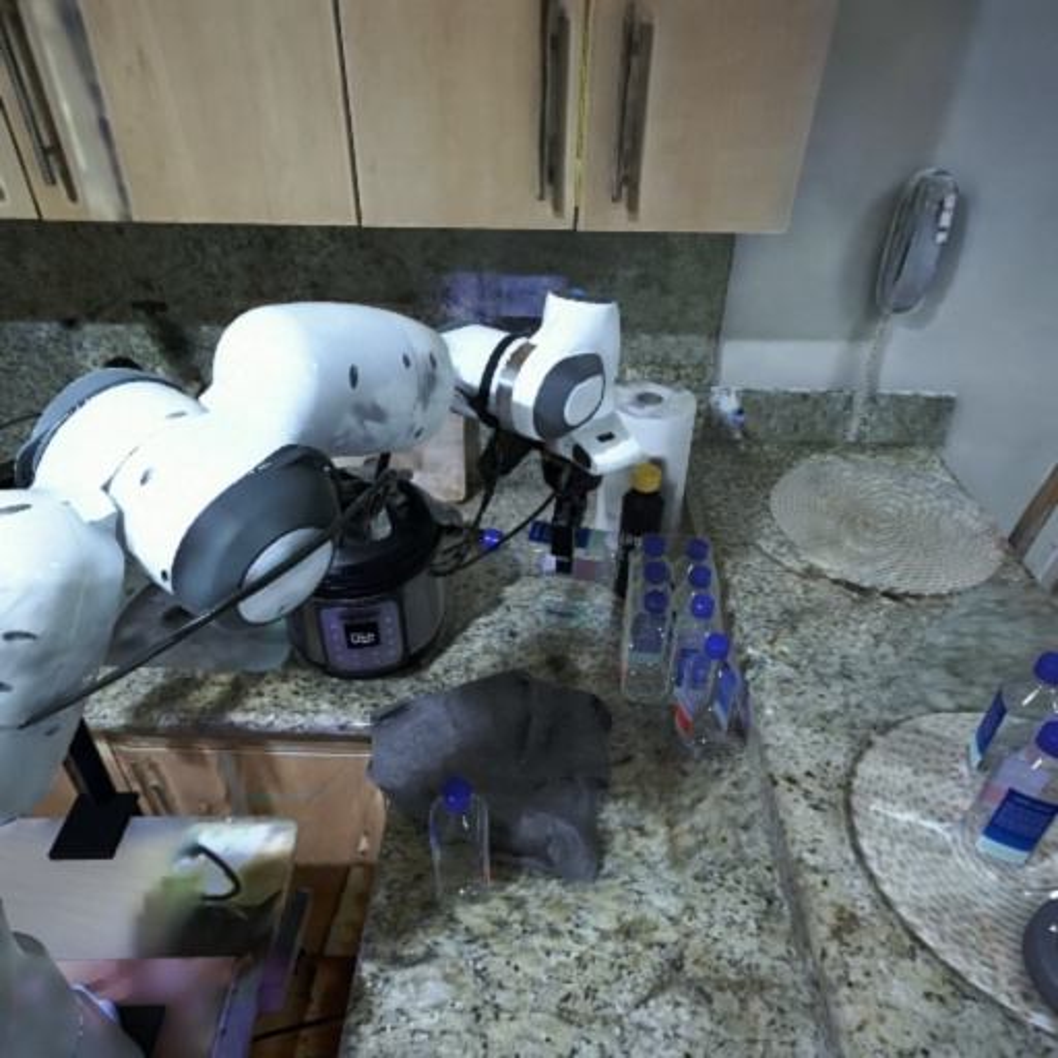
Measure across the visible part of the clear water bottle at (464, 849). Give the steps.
True size ≈ 5.7 cm
Opposite edges: (432, 851), (487, 848)
Size in pixels = √((487 − 432)² + (851 − 848)²) = 55 px
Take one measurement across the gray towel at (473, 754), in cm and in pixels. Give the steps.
True size ≈ 32.4 cm
Opposite edges: (372, 726), (603, 790)
Size in pixels = √((603 − 372)² + (790 − 726)²) = 240 px
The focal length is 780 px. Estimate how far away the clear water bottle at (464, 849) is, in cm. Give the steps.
Depth = focal length × true size / size in pixels = 780 × 5.7 / 55 = 80.8 cm
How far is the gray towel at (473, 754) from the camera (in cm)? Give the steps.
Depth = focal length × true size / size in pixels = 780 × 32.4 / 240 = 105.3 cm
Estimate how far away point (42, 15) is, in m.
0.87
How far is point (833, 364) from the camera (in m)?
1.43
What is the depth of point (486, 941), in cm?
84.5
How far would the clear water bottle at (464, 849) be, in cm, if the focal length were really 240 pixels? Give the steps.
Depth = focal length × true size / size in pixels = 240 × 5.7 / 55 = 24.9 cm
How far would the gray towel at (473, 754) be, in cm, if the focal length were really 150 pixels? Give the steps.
Depth = focal length × true size / size in pixels = 150 × 32.4 / 240 = 20.2 cm
